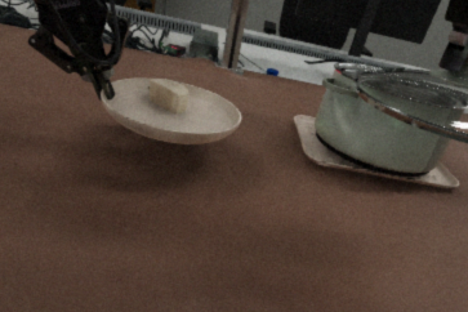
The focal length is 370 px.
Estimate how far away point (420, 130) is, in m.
0.590
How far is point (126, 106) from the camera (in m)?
0.542
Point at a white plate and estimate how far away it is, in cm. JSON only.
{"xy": [197, 128], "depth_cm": 54.2}
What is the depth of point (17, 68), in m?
0.718
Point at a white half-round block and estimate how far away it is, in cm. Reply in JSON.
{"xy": [159, 90], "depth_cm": 55.9}
